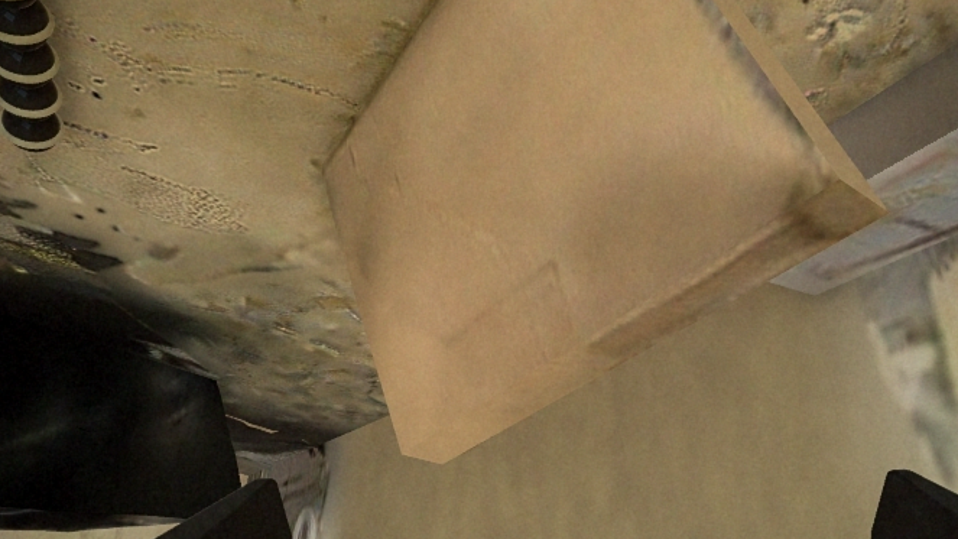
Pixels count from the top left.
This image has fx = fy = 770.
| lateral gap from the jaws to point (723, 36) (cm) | 4.5 to the right |
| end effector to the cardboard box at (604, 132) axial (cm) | 17.7 |
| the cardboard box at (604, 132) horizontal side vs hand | right |
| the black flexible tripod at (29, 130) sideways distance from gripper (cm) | 26.6 to the left |
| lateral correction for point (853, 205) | right |
